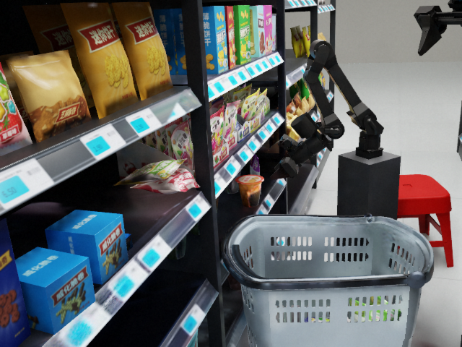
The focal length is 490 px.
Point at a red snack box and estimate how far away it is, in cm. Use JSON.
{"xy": [229, 43], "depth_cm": 121.2}
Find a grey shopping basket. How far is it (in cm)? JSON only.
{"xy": [338, 286], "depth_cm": 103.9}
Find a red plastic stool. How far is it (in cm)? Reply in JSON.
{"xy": [426, 199], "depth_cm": 176.2}
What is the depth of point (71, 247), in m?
0.709
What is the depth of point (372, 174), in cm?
152.4
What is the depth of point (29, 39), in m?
1.021
